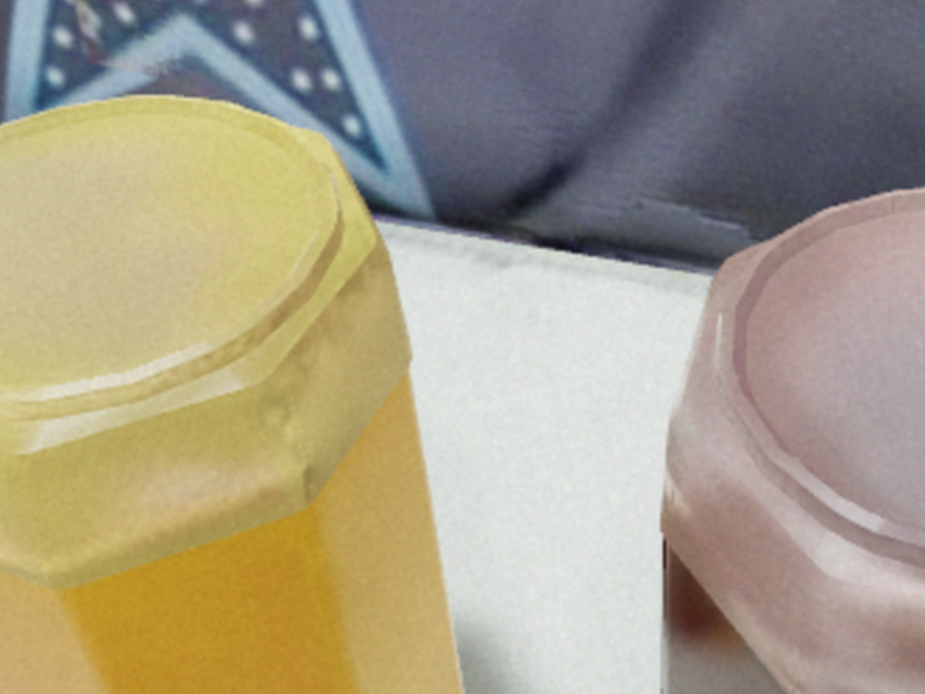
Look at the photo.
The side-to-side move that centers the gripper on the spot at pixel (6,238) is 7 cm to the left.
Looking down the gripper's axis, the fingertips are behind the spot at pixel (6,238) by 8 cm.
